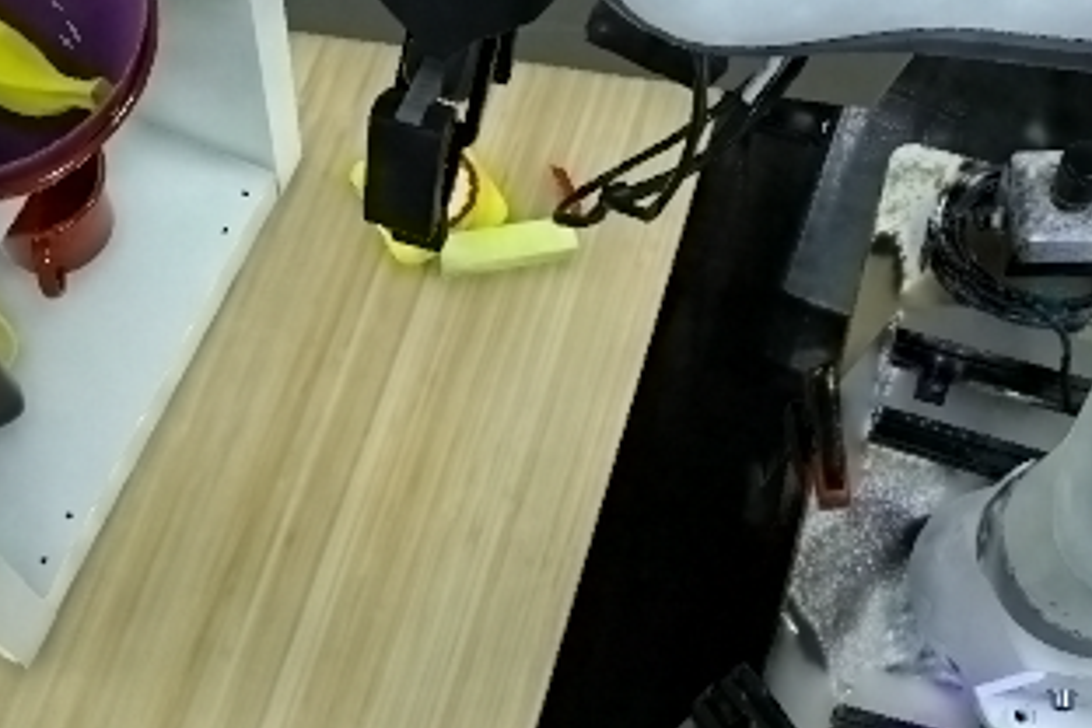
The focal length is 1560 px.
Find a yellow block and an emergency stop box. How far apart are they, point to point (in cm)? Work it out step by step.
Yellow block: at (463, 246), depth: about 109.9 cm
Emergency stop box: at (1072, 232), depth: about 109.8 cm
Difference across the image: about 42.8 cm
Depth difference = 109.9 - 109.8 = 0.1 cm
Distance = sqrt(difference across the image^2 + depth difference^2) = sqrt(42.8^2 + 0.1^2) = 42.8 cm
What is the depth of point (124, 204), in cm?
109.8
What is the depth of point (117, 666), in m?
1.00
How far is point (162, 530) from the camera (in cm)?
104.2
